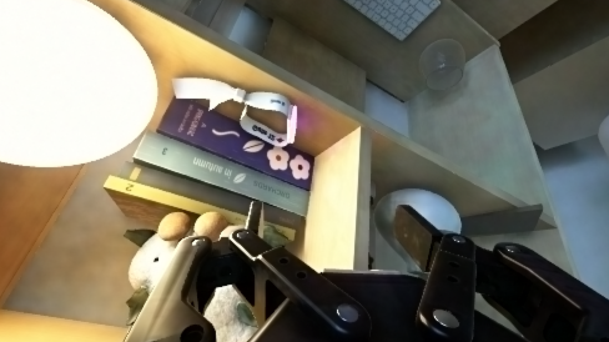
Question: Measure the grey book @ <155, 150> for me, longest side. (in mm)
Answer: 204 millimetres.

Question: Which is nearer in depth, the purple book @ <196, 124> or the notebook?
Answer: The purple book.

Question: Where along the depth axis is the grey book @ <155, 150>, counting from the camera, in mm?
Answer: 254 millimetres.

